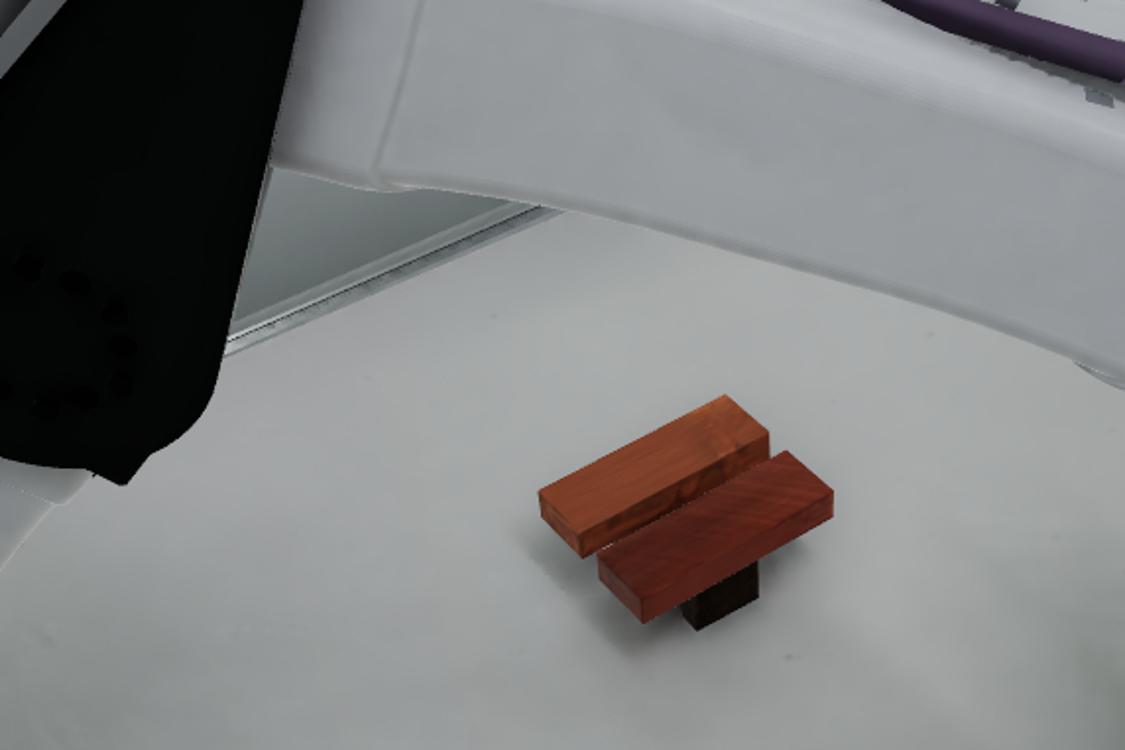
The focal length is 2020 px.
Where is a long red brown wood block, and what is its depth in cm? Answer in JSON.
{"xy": [744, 528], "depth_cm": 73.9}
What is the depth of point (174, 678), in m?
0.762
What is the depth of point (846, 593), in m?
0.774
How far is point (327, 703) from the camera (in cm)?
75.0
